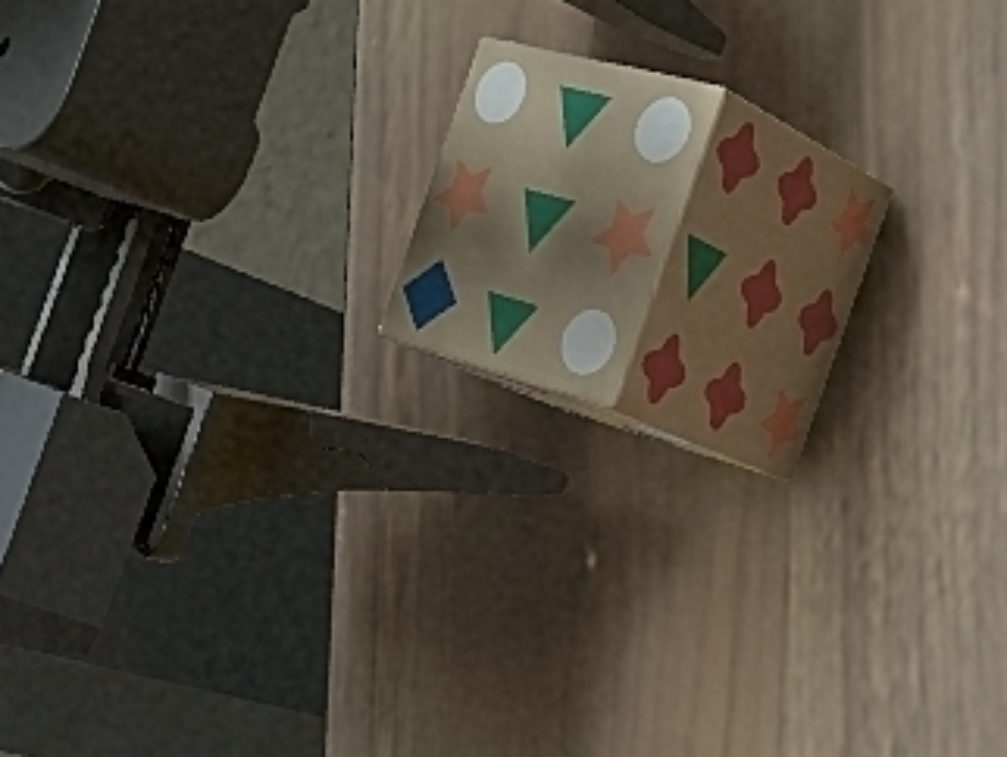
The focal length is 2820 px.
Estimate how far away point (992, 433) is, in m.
0.489
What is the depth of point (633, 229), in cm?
47.0
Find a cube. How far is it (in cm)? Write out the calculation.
Pixel: (761, 239)
Endpoints: (433, 175), (847, 320)
Size in pixels = √((847 - 433)² + (320 - 175)²) = 439 px
Actual size ≈ 7.8 cm
Distance = focal length × actual size / size in pixels = 2820 × 7.8 / 439 = 50.1 cm
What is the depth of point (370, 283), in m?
0.582
